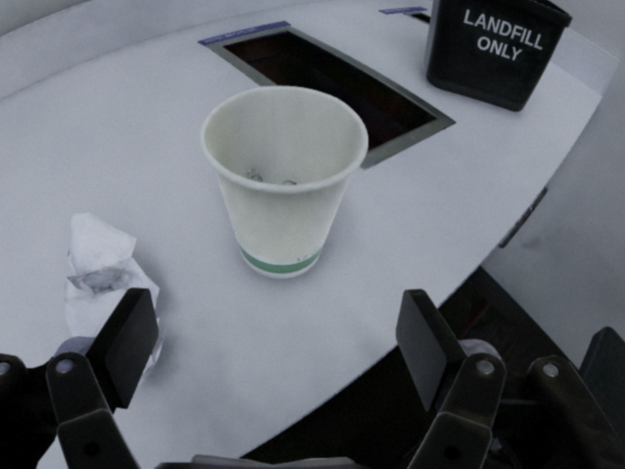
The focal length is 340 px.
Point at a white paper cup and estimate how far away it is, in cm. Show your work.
Pixel: (318, 158)
Opposite edges: (263, 86), (324, 243)
Apparent size = √((324 - 263)² + (243 - 86)²) = 168 px
True size ≈ 10.4 cm
Depth = focal length · true size / apparent size = 340 · 10.4 / 168 = 21.0 cm
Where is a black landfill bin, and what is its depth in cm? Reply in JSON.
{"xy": [492, 24], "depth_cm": 32.1}
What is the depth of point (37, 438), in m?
0.062
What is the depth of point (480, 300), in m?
1.108
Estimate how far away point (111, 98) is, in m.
0.400
